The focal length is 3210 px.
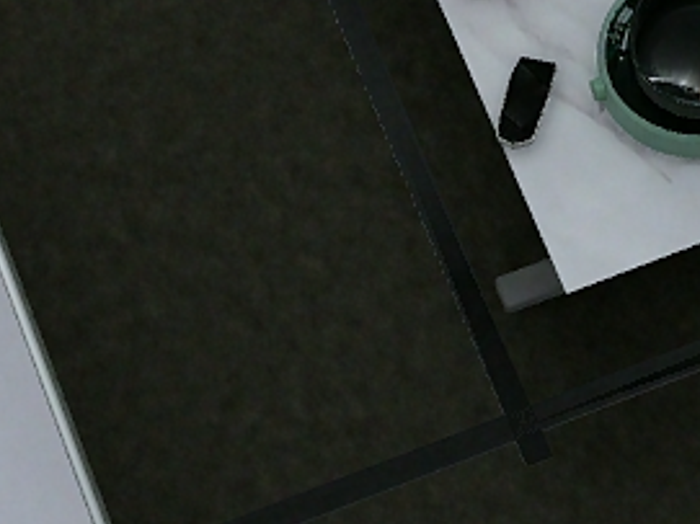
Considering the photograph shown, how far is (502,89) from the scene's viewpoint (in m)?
4.536

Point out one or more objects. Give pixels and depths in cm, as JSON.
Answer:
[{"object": "black pot", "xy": [688, 16], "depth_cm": 448.9}]

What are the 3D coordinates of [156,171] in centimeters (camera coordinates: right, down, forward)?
(-31.7, -14.8, 526.7)

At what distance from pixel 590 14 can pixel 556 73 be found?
0.104m

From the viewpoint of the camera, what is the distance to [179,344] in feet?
16.949

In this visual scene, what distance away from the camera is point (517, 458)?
5087mm

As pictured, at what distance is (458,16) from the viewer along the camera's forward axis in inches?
180.11

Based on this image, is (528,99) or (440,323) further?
(440,323)

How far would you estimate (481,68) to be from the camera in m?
4.547

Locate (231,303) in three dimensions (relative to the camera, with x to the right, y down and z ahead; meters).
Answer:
(-0.192, 0.067, 5.187)

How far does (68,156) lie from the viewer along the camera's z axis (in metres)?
5.281

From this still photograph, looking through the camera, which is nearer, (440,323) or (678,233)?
(678,233)

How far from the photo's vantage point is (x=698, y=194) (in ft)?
14.678

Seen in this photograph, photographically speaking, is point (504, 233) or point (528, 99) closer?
point (528, 99)

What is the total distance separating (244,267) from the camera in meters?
5.207

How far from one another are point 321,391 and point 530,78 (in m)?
0.828

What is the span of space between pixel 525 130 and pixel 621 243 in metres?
0.210

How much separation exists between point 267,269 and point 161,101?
0.345m
